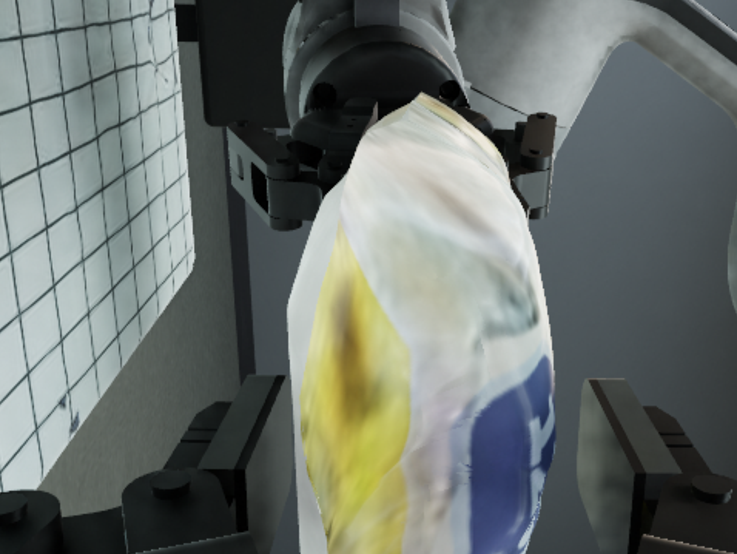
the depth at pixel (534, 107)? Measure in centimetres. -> Estimated at 49.1 centimetres.
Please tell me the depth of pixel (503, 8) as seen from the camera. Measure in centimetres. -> That's 47.7 centimetres.
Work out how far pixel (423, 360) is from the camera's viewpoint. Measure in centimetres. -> Roughly 12.5 centimetres from the viewpoint.
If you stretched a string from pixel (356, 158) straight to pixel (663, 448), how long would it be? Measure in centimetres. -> Straight line: 6.1 centimetres.
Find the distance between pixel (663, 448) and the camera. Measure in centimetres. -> 12.4 centimetres.
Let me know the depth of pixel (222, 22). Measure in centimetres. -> Looks like 145.7 centimetres.
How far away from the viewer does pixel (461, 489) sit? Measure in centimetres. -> 13.7 centimetres, roughly.
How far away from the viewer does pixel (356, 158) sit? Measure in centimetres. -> Its depth is about 13.0 centimetres.
